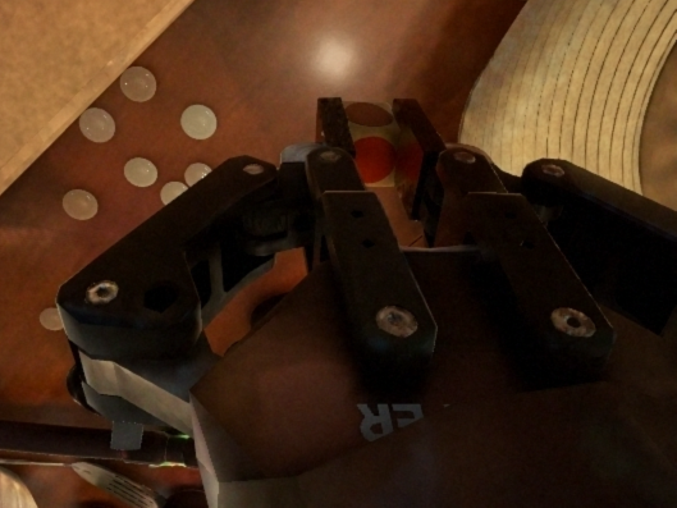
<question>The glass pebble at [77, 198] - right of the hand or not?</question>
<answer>no</answer>
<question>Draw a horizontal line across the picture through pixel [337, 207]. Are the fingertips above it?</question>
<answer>yes</answer>
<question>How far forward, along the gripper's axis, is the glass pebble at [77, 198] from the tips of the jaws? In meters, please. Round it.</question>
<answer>0.12</answer>
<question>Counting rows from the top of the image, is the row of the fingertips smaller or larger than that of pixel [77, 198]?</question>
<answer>smaller</answer>
